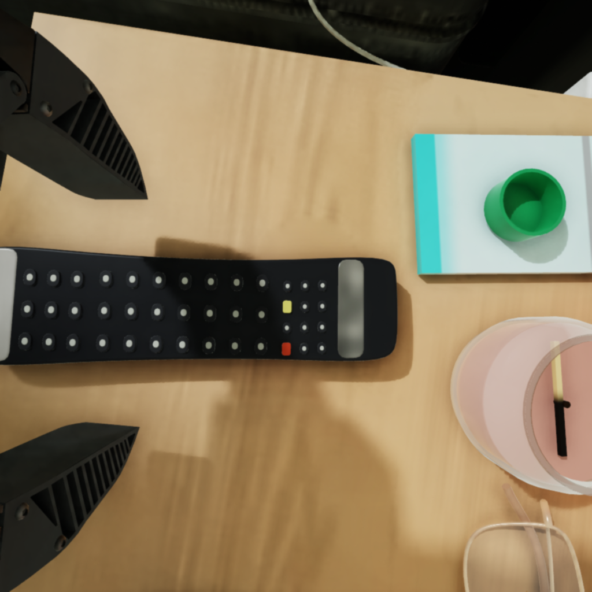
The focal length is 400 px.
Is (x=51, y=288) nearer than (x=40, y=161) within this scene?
No

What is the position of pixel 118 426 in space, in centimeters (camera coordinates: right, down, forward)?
(-6.8, 5.0, 15.5)

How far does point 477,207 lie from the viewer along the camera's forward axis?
0.19 meters

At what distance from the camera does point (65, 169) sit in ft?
0.45

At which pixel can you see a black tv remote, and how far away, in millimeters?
[197, 297], 173 millimeters

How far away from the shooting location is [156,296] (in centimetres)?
17.2

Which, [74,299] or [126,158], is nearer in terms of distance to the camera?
[126,158]

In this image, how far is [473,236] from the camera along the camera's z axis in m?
0.19

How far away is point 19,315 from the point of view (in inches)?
6.64

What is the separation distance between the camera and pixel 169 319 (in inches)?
6.75

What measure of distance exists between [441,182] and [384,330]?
0.255 feet

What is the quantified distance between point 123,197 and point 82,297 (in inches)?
1.83

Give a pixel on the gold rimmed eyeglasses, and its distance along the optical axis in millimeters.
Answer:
(488, 560), 183 millimeters

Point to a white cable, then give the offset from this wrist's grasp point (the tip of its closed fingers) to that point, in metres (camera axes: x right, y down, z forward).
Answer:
(343, 40), offset (0.109, -0.215, 0.145)

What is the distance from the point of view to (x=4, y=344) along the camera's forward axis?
0.17 meters

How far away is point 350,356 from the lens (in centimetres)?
17.4

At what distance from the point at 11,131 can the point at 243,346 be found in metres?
0.11

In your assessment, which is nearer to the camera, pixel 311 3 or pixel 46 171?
pixel 46 171

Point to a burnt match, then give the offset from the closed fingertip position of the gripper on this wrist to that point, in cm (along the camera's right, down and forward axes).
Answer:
(560, 435), offset (17.2, 4.6, -2.7)

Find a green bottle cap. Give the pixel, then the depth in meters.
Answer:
(507, 214), 0.191 meters

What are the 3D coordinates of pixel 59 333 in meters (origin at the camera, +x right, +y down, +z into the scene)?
(-0.099, 0.016, 0.169)

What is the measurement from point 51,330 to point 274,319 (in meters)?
0.09
